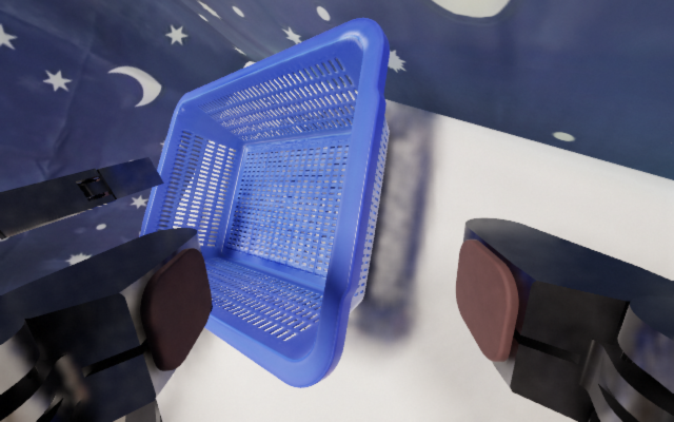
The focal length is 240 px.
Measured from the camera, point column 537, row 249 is 6.9 centimetres away.
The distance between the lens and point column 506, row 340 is 6.2 centimetres.
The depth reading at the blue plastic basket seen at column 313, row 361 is 15.0 centimetres.
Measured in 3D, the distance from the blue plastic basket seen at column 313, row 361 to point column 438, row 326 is 12.0 centimetres.
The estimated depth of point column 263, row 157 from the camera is 38.9 centimetres.
